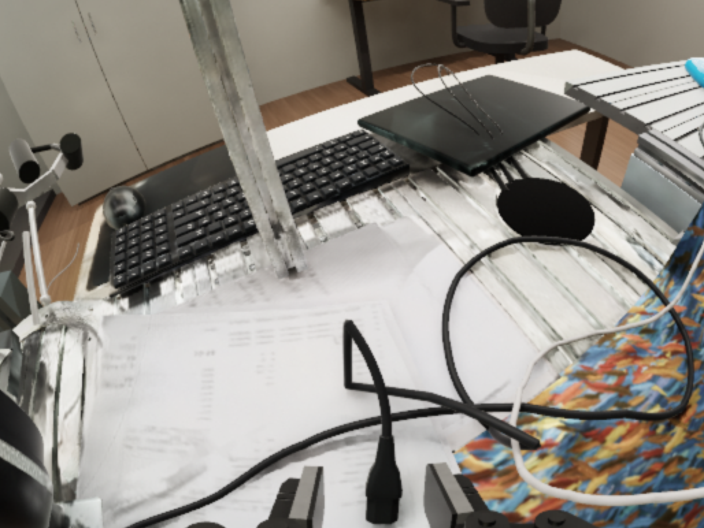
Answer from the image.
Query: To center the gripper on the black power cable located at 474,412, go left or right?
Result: right
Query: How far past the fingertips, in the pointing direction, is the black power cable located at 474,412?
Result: approximately 6.3 cm
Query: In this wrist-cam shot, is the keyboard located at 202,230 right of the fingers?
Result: no
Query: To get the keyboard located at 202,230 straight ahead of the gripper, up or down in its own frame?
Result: up
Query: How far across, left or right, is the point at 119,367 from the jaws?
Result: 21.7 cm left
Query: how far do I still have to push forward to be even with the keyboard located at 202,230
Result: approximately 28.5 cm
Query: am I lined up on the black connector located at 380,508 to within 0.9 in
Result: no
